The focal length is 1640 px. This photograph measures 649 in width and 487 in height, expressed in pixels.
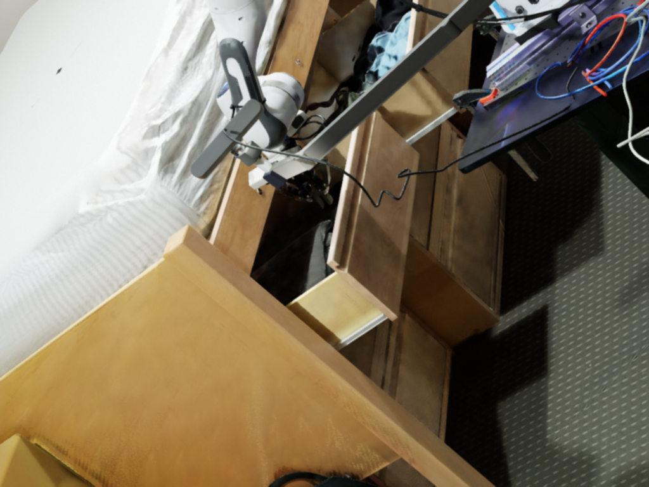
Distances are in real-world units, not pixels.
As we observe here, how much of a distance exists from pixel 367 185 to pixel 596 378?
27.51 inches

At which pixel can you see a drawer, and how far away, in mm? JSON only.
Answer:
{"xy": [480, 188], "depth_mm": 4603}

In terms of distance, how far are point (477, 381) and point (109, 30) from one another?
1.330 meters

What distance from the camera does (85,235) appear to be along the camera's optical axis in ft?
11.347

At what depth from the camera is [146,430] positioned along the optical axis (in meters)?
3.680

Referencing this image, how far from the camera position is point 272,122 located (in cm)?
329.4

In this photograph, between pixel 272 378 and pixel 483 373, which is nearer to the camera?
pixel 272 378

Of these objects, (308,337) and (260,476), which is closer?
(308,337)

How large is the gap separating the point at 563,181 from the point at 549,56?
132.6 cm

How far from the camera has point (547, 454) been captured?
3.728 metres

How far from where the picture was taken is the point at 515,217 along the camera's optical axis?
4573 mm

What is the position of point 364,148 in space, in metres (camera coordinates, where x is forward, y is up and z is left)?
(3.767, 0.219, -0.092)

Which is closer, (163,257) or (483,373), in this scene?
(163,257)

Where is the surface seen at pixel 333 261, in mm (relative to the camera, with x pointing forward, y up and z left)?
(3398, -37, -19)

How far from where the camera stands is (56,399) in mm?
3662

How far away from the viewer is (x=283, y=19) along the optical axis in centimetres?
401.7

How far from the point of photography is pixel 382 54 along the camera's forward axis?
4.225 metres

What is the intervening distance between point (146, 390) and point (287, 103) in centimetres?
72.9
